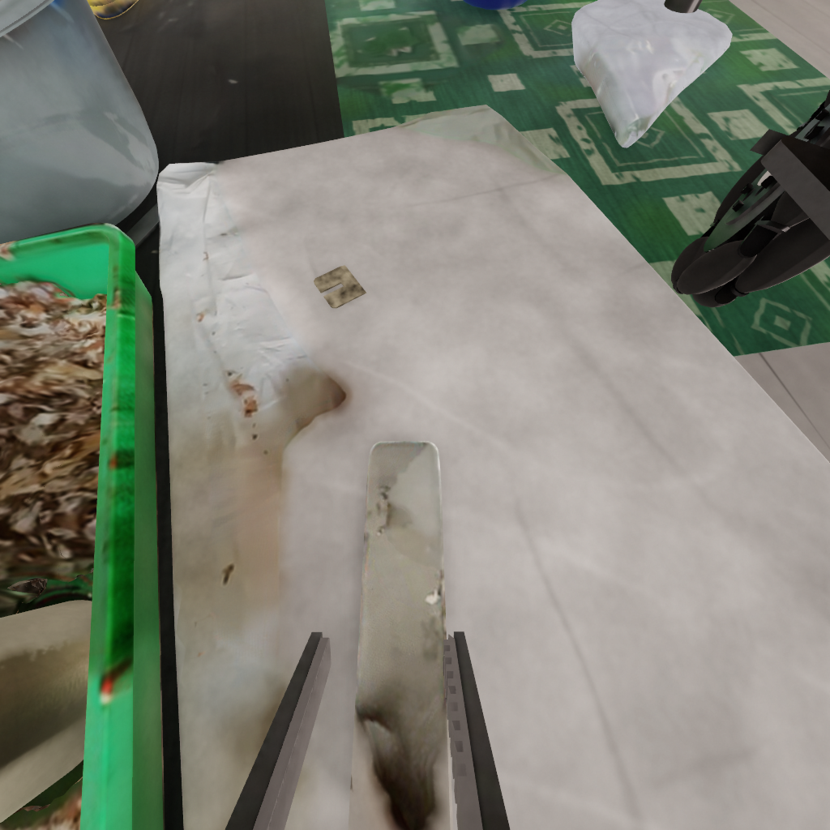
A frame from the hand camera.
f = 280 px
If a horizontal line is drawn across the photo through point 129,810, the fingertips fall above it.
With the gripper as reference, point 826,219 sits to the right.
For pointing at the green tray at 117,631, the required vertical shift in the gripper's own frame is down.
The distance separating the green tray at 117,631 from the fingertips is 15 centimetres.
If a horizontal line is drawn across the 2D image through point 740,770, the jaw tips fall above it.
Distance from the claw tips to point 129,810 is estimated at 15 centimetres.
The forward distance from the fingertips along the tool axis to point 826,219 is 5 centimetres.
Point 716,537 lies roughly 25 centimetres from the fingertips.
